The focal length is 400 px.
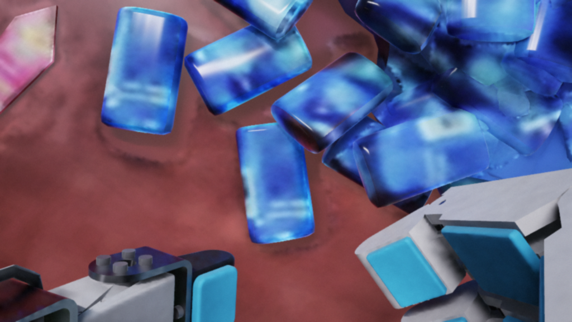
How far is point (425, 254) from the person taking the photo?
0.435 feet

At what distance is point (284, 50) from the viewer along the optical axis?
8.49 inches

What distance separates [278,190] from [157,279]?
102 mm

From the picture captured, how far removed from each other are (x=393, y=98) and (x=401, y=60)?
2.0 cm

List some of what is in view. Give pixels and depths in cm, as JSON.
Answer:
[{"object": "glossy blue block", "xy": [279, 161], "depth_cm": 21.3}]

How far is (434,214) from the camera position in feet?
0.424

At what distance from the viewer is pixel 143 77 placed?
0.673 feet

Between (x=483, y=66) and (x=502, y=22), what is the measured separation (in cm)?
3.0

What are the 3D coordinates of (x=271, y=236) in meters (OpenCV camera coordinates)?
(-0.007, 0.039, 0.210)

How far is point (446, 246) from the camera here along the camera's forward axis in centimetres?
13.4

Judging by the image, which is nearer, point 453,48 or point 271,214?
point 453,48

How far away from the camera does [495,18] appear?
162mm

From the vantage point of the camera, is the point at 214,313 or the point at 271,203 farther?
the point at 271,203

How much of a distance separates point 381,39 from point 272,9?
6.9 cm

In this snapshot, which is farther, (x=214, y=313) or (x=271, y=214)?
(x=271, y=214)

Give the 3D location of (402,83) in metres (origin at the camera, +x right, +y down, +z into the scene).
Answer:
(0.063, -0.042, 0.218)

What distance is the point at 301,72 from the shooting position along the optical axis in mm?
223

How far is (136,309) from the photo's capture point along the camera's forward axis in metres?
0.108
